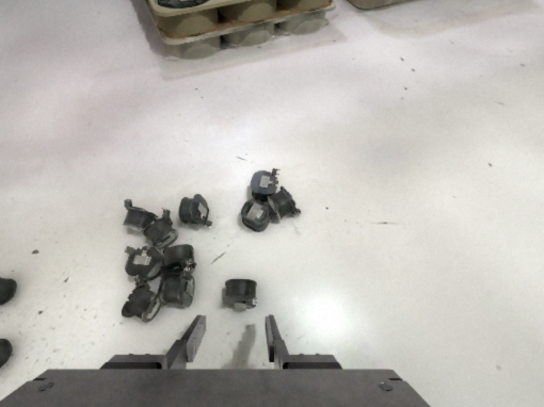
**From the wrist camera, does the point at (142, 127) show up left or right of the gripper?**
The point at (142, 127)? left.

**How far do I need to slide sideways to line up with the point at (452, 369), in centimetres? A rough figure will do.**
That's 20 cm to the right.

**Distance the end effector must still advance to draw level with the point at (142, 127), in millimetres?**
173 mm from the fingertips.

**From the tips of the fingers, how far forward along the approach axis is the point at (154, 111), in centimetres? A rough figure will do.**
Estimated 19 cm.

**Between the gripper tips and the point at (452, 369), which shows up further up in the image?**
In the image, the gripper tips appear further up.

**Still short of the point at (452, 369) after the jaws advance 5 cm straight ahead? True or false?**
False.

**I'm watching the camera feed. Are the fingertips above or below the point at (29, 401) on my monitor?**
The fingertips appear above the point at (29, 401) in the picture.

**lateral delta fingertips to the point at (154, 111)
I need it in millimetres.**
Roughly 140 mm to the left.

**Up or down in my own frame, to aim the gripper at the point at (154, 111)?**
Move the gripper up.

